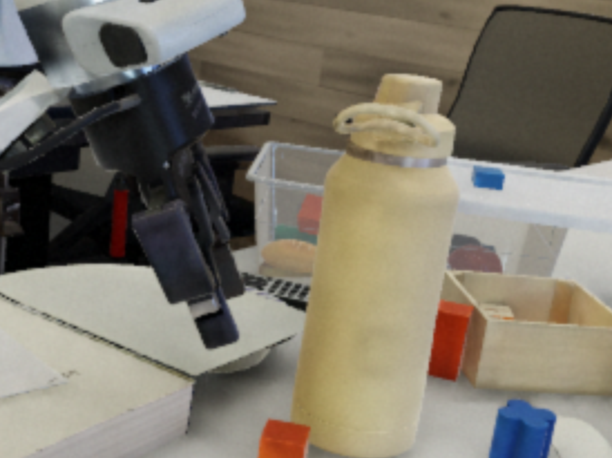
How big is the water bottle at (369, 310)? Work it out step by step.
Real size ≈ 20.9 cm
Edges: (343, 455), (398, 156)
Size in pixels = √((398 - 343)² + (455 - 156)²) = 304 px
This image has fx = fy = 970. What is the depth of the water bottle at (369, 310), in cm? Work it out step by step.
Distance from the camera = focal length · real size / size in pixels = 970 · 20.9 / 304 = 66.7 cm
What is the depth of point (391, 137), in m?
0.61
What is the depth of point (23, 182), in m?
1.03
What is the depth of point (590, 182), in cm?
110.3
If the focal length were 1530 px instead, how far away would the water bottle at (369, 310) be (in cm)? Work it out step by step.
Distance from the camera = focal length · real size / size in pixels = 1530 · 20.9 / 304 = 105.2 cm
